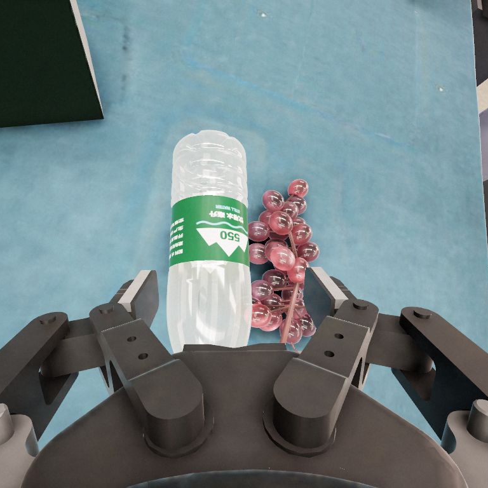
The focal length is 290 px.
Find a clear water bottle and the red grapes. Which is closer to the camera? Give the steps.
Clear water bottle: pixel (219, 194), depth ≈ 21.7 cm
Red grapes: pixel (300, 323), depth ≈ 25.1 cm
Compare the depths: 21.7 < 25.1
Answer: clear water bottle
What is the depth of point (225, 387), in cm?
7.2
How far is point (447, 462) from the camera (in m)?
0.054
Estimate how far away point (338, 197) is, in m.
0.322
